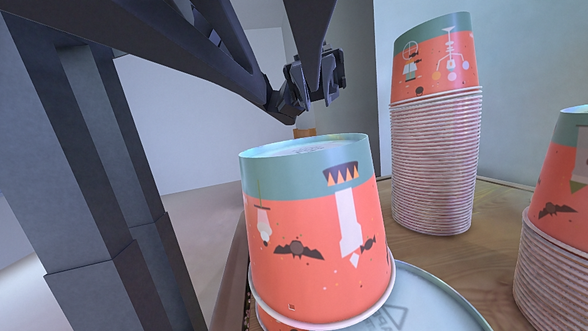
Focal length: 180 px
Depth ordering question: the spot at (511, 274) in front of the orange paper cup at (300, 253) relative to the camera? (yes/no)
no

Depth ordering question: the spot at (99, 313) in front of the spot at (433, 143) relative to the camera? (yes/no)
yes

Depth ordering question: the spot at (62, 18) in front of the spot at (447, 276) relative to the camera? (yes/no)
yes

